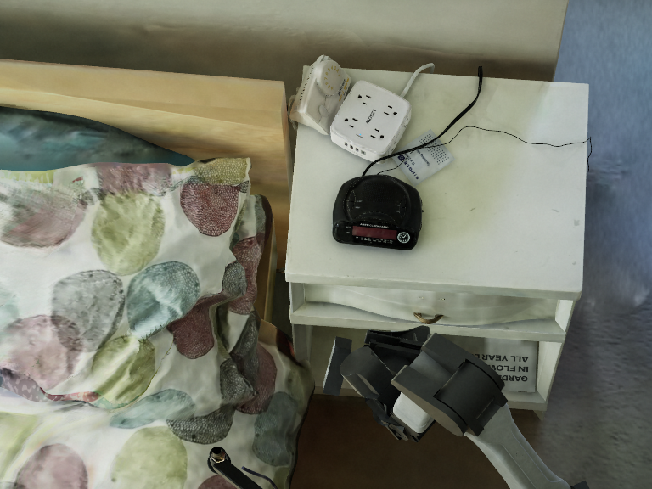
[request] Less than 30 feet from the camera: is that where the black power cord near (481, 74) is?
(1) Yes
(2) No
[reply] 1
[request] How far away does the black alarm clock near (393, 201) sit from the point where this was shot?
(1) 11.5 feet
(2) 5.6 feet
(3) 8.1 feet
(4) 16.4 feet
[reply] 1
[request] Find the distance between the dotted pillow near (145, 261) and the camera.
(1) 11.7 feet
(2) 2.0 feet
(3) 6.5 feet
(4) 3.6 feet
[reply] 1
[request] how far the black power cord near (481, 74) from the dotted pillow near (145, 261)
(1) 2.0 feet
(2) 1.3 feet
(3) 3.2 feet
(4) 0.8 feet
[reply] 1
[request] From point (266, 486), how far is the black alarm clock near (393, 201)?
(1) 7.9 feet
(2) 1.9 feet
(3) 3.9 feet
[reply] 2
